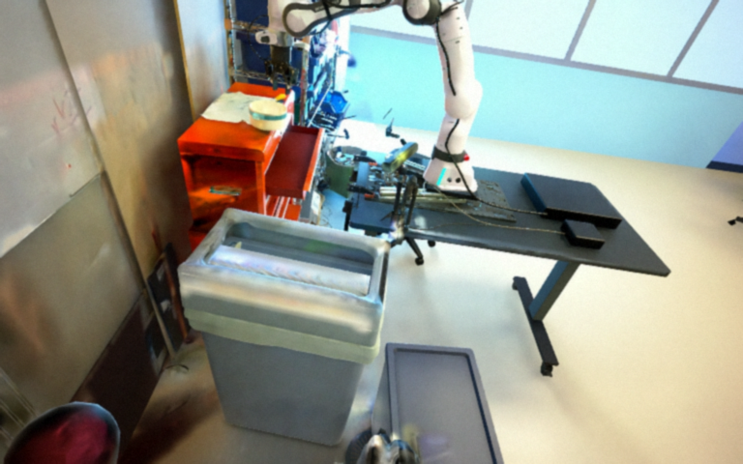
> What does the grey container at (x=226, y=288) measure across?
30.2cm
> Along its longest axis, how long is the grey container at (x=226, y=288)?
49.1cm
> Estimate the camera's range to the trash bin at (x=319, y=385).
110.7cm
